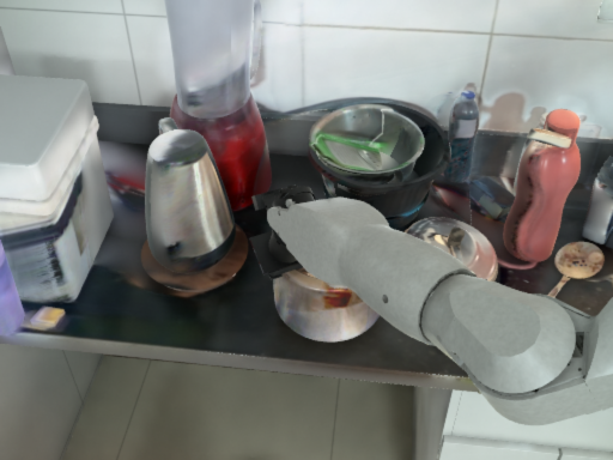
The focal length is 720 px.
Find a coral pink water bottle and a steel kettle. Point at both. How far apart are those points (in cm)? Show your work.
Coral pink water bottle: at (530, 209), depth ~ 136.6 cm
Steel kettle: at (174, 191), depth ~ 125.4 cm
Difference in the image plane ~ 65.7 cm
Depth difference = 136.6 - 125.4 = 11.2 cm
Distance = sqrt(difference in the image plane**2 + depth difference**2) = sqrt(65.7**2 + 11.2**2) = 66.6 cm
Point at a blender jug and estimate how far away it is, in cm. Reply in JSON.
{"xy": [206, 72], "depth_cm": 134.7}
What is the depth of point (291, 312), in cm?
123.0
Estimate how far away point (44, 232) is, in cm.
123.2
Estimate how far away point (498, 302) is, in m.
0.702
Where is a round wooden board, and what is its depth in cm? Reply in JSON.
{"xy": [193, 282], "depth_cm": 135.9}
